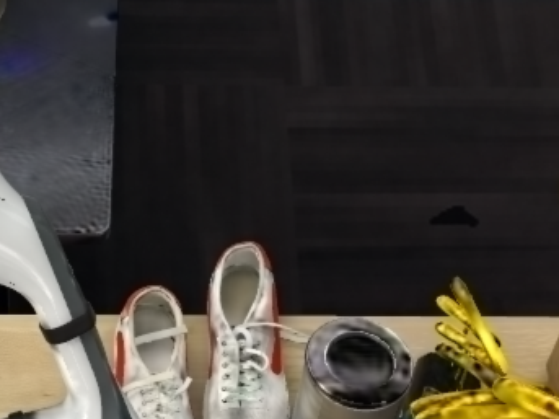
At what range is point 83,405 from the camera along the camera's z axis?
4.571 ft

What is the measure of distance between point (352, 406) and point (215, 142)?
4.615 ft

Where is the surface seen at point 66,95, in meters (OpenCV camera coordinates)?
(-0.231, -0.124, 2.006)

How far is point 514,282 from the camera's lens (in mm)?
2918

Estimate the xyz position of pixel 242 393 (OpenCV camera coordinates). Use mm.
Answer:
(-35, 174, 1753)

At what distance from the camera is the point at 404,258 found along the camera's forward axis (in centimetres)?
292.3

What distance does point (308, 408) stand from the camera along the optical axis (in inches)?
66.31

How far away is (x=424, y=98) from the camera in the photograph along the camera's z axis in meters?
3.096

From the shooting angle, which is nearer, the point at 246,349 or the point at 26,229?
the point at 26,229

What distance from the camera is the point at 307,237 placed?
9.602ft

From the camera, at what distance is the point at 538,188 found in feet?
9.909

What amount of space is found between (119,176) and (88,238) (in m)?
1.038

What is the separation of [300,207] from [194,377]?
1158mm

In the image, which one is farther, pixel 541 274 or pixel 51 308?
pixel 541 274

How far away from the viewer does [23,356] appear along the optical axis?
5.938ft

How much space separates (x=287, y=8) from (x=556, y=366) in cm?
147.3

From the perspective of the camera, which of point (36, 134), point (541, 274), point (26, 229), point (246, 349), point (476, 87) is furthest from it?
point (476, 87)
